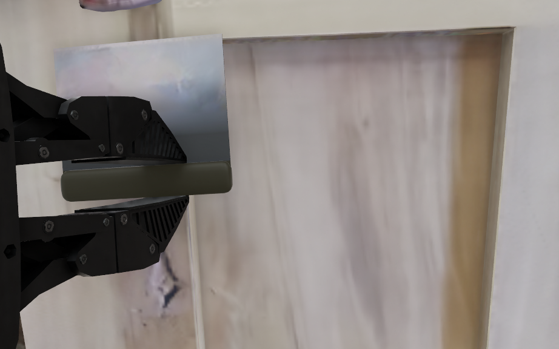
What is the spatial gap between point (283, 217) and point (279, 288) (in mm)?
57

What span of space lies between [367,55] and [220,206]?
5.88 inches

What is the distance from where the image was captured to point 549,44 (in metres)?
0.196

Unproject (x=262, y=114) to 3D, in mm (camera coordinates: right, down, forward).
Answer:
(-12, -42, 233)

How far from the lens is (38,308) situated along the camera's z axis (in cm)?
26.1

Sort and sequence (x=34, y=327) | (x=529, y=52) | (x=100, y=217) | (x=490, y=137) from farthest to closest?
1. (x=34, y=327)
2. (x=490, y=137)
3. (x=529, y=52)
4. (x=100, y=217)

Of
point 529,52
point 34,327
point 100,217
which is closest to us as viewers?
point 100,217

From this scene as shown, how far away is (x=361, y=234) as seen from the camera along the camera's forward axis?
9.50 inches

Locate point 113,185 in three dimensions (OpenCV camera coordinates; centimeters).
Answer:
(-10.2, 0.6, 20.7)

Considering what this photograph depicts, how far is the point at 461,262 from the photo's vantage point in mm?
238

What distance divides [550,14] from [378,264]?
0.194 metres

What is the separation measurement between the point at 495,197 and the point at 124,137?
228mm

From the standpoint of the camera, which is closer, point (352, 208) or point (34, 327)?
point (352, 208)

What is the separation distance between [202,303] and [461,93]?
244mm

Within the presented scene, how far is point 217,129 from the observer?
0.203 meters

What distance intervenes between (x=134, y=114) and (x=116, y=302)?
0.559ft

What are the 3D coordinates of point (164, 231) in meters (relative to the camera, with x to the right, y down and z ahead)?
(-0.059, 0.029, 0.174)

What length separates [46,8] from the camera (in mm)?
221

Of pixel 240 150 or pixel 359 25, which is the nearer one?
pixel 359 25

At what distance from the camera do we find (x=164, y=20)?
0.707 feet

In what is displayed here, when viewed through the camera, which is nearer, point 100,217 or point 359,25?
point 100,217

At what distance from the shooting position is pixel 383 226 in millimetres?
239

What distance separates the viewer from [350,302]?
0.824 ft
